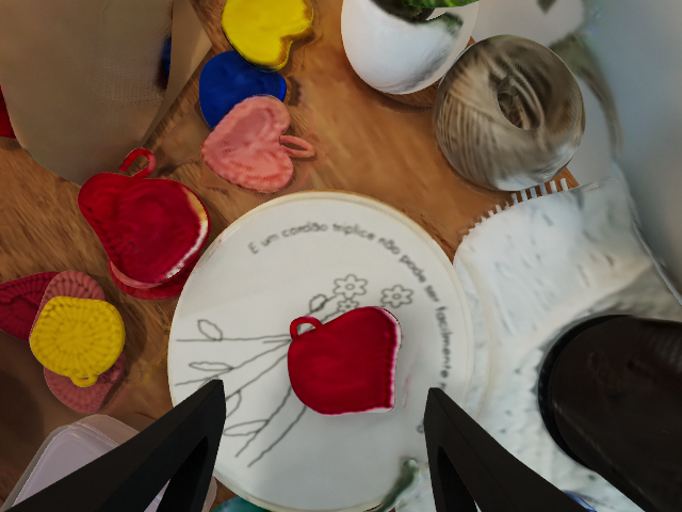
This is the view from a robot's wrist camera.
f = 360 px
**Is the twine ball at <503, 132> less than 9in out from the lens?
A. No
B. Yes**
B.

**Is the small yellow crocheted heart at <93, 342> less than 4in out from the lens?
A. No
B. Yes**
A.

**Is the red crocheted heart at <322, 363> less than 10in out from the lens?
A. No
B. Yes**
B.

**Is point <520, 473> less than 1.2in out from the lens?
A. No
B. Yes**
A.

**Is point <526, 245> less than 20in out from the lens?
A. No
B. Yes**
B.

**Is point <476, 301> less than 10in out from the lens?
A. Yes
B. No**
A.

